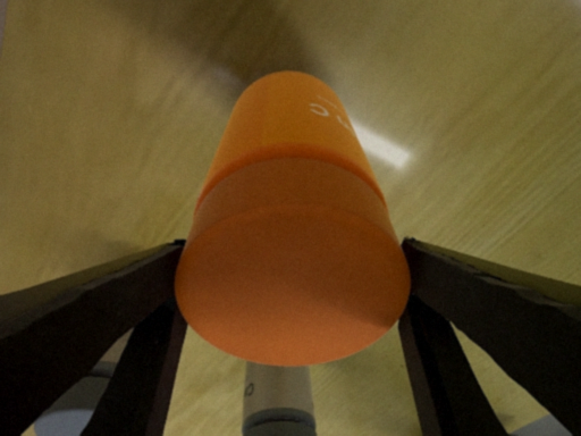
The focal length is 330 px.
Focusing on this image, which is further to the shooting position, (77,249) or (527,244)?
(527,244)

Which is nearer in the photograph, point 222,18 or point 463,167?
point 222,18

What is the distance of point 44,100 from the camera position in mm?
166

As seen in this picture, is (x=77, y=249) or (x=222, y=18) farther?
(x=77, y=249)

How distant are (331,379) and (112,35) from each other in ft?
1.084

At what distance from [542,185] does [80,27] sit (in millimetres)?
272

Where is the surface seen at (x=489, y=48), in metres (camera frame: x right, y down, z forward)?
(0.098, -0.084, 0.164)

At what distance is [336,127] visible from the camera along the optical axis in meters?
0.091

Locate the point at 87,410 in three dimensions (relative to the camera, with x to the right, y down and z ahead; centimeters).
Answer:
(-9.3, 8.9, 15.3)

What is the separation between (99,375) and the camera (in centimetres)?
16.9

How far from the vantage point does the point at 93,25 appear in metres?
0.149

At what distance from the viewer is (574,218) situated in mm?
230

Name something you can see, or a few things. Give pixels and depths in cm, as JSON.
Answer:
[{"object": "orange bottle lid", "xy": [281, 281], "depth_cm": 6.6}]

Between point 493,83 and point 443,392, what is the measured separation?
0.171 m

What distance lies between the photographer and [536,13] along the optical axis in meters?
0.156

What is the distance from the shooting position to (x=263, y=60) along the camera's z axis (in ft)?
0.530

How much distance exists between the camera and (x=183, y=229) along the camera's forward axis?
217 mm

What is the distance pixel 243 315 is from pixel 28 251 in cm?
22.1
